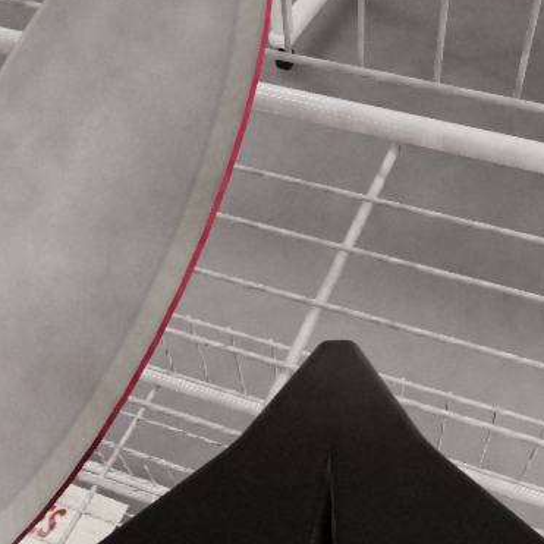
Q: At what distance from the camera does point 137,34 appear, in metres? Answer in JSON.
A: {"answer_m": 0.082}
Q: how far between point 383,56 and point 101,197
(Unit: metres) Answer in JSON.
A: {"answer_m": 1.309}
Q: How far does point 137,34 sit from the container at 159,53, in metres? Answer in JSON.
A: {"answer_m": 0.009}
Q: Next, the distance between point 494,195 and point 257,257. (Unit: metres) Answer in JSON.
A: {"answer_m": 0.377}
Q: Which of the container at 159,53 and point 494,195 is at the front, depth-wise? Answer in JSON.
A: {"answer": "container at 159,53"}
Q: Does point 472,301 appear closer to the camera than point 101,197 in this picture? Answer in JSON.
A: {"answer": false}
Q: If you measured straight from point 472,301 to point 421,298 with a ruler, what would you get, in metres? Answer in JSON.
A: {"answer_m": 0.070}
Q: How far is point 421,298 from where the picture was taken, in metres? Answer in JSON.
A: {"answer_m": 0.938}
